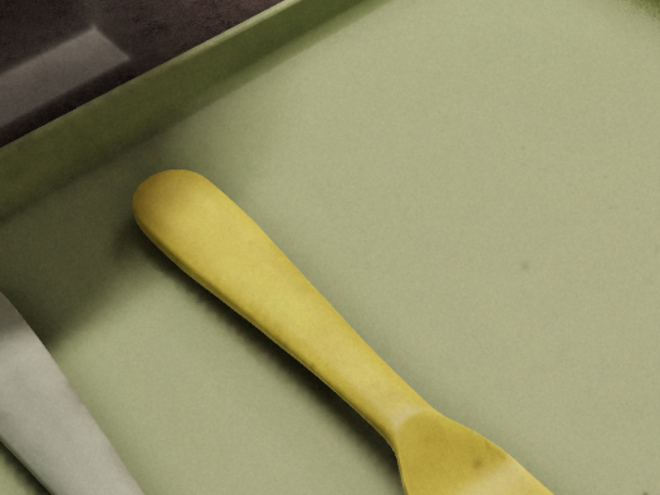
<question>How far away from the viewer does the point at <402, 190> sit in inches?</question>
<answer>12.5 inches.</answer>
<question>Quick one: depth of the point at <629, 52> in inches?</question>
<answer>13.7 inches.</answer>
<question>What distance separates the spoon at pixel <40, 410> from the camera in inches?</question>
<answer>10.6 inches.</answer>
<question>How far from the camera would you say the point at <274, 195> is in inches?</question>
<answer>12.6 inches.</answer>
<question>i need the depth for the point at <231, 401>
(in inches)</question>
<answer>10.9 inches.</answer>
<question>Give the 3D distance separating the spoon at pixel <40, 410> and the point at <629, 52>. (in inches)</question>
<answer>7.4 inches.</answer>
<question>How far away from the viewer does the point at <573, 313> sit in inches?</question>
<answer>11.3 inches.</answer>
